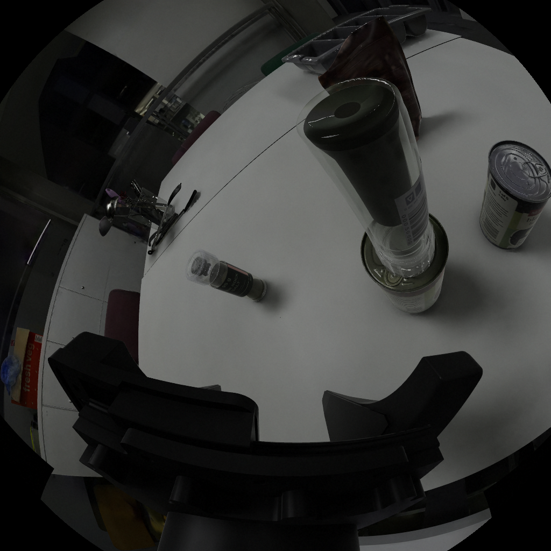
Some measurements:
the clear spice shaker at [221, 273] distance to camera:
30.8 centimetres
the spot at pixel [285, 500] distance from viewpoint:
2.5 centimetres
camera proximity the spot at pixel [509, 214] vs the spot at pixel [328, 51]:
The spot at pixel [509, 214]
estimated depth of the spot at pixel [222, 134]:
82.3 centimetres
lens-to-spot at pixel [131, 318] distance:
117.5 centimetres
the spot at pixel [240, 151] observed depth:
63.3 centimetres
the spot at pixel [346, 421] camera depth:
9.3 centimetres
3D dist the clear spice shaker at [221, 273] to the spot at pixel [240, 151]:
51.0 centimetres
